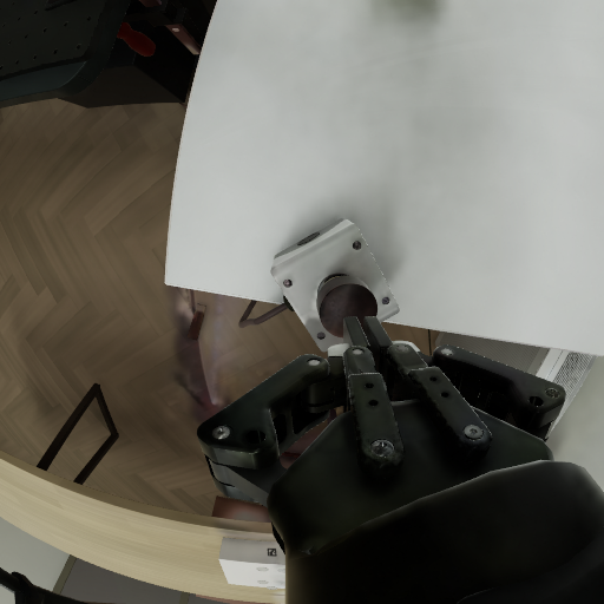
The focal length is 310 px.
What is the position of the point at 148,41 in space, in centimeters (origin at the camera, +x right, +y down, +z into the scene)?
(-20.7, -34.9, 28.0)

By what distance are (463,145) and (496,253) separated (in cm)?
11.3

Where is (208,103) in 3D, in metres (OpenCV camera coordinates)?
(-0.084, -0.179, 0.234)

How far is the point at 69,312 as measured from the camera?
41.95 inches

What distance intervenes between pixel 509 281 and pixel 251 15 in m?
0.38

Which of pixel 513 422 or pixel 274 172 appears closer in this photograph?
pixel 513 422

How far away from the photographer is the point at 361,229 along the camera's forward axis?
27.2 centimetres

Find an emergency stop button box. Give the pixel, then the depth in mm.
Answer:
(346,282), 190 mm

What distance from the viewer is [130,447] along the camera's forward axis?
1.30 m

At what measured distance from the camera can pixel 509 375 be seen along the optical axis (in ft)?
0.32

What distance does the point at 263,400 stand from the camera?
0.10 m

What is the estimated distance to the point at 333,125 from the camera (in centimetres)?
24.2

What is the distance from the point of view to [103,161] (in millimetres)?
883

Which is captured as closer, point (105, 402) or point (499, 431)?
point (499, 431)

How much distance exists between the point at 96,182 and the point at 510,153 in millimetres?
1199

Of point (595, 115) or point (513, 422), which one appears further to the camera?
point (595, 115)

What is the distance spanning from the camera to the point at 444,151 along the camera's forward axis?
0.810 feet

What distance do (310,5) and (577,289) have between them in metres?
0.44
